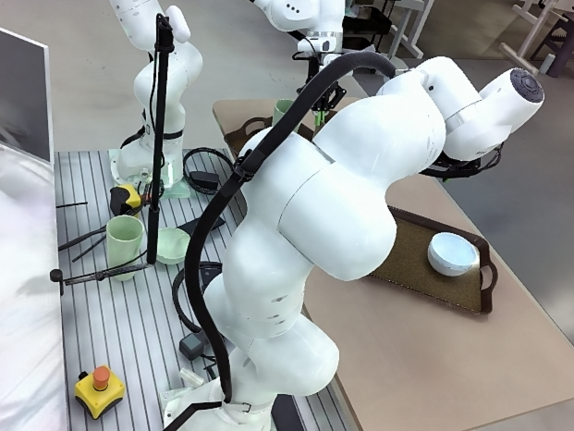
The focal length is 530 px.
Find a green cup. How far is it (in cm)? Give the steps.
Position in the image: (128, 234)
Endpoints: (125, 215), (125, 262)
Size in the image = 262 − 215 = 47 px
Real size ≈ 11.3 cm
Depth = focal length × real size ÷ size in the image = 530 × 11.3 ÷ 47 = 127.4 cm
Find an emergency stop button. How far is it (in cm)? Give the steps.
Position in the image: (106, 396)
Endpoints: (82, 371), (112, 406)
Size in the image = √((112 − 82)² + (406 − 371)²) = 46 px
Real size ≈ 9.9 cm
Depth = focal length × real size ÷ size in the image = 530 × 9.9 ÷ 46 = 114.1 cm
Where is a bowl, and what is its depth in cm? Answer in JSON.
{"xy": [463, 251], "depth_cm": 136.3}
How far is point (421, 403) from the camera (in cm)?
107.5
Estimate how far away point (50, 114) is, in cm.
122.9
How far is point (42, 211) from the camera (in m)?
1.381
